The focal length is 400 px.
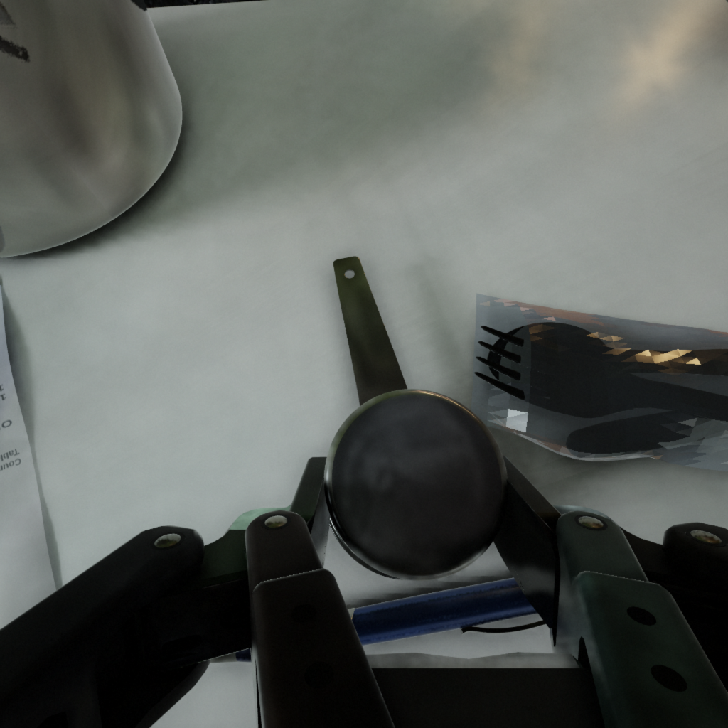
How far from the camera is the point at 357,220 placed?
0.635ft

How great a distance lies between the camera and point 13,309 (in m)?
0.173

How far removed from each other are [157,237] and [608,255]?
0.693 ft

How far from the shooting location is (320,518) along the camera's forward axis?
0.097m

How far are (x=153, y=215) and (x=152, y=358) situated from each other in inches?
2.98

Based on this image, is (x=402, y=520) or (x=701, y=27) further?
(x=701, y=27)

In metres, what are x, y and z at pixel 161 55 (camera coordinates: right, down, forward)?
(-0.093, -0.141, 0.184)

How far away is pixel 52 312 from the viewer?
17.3 centimetres

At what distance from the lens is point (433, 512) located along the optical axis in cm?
10.1

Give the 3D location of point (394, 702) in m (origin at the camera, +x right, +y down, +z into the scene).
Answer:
(0.003, 0.039, 0.046)

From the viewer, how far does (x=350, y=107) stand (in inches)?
8.74

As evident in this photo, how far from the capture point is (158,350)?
0.167 meters

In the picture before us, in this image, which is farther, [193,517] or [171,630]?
[193,517]

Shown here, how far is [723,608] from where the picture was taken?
69mm

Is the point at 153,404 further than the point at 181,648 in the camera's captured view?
Yes

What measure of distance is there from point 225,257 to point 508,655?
0.584 ft

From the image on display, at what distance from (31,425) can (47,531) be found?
0.041 metres
